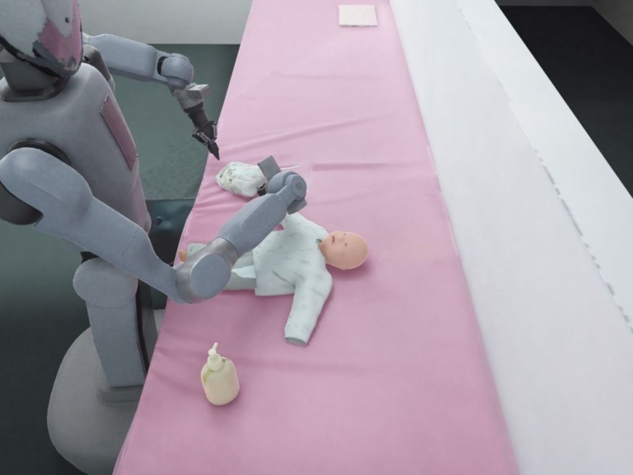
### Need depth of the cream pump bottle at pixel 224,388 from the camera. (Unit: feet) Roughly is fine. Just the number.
3

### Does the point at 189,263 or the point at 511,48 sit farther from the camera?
point at 511,48

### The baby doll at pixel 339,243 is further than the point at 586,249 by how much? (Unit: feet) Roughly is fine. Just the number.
2

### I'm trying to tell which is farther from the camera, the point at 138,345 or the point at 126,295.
point at 138,345

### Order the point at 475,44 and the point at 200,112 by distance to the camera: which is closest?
point at 475,44

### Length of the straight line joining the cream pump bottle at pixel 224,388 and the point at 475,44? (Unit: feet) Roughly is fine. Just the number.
3

